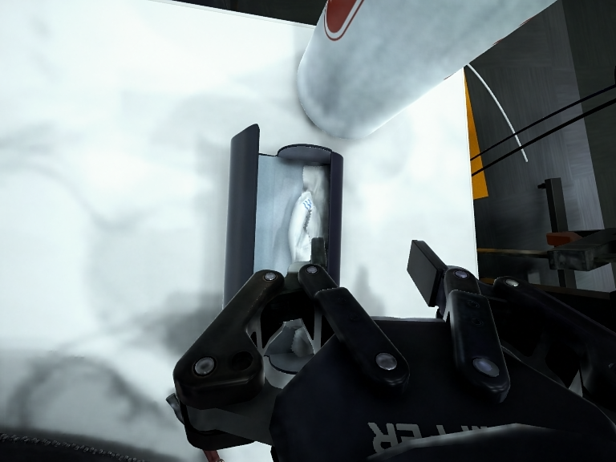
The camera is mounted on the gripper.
(1) With pixel [568, 427] as zero, what's the depth of pixel [607, 342]? [meters]
Solution: 0.021 m
(2) How distant is the glasses case at [265, 188] from pixel [607, 342]? [meters]
Solution: 0.200 m
(3) quick q: pixel [328, 449] under 0.043 m from the cam?
Solution: No
(4) Tell me the distance between the camera and pixel [559, 148]. [meters]
Solution: 1.414 m
(5) Of pixel [578, 421] and pixel [110, 348], is the latter farther from the camera?
Solution: Yes
(6) Measure how far pixel [568, 427] and pixel [559, 148] are from each other. [meters]
Solution: 1.894 m
(7) Estimate depth: the glasses case at [265, 188]. [meters]
Solution: 0.222 m
